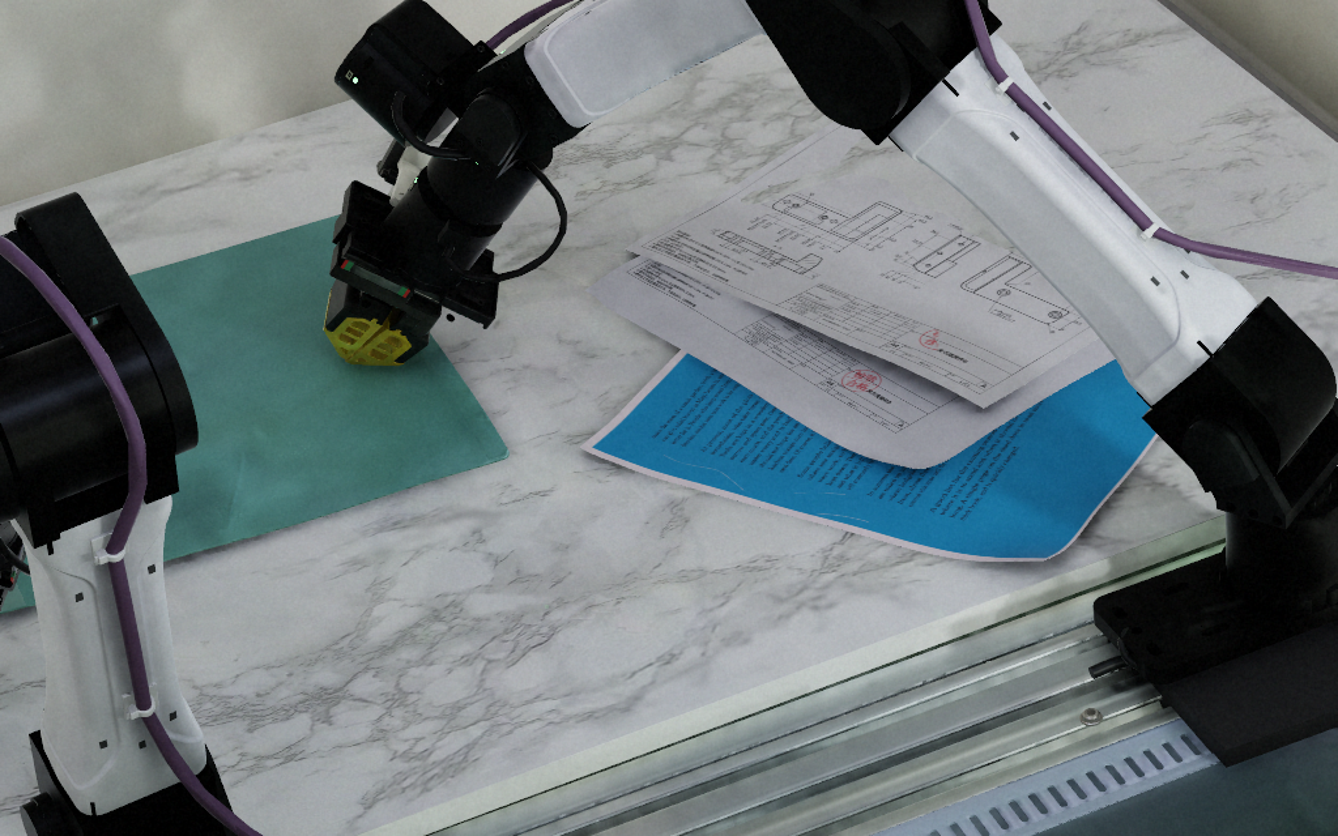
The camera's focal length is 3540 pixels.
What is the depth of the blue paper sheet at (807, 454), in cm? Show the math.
Real size ≈ 31.4 cm
Edges: (586, 450), (1138, 462)
Size in the image = sqrt((1138 - 586)^2 + (462 - 450)^2) = 552 px
Depth = focal length * real size / size in the image = 3540 * 31.4 / 552 = 201.4 cm
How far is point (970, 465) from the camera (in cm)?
198.8
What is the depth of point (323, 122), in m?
2.382
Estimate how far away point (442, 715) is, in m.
1.863
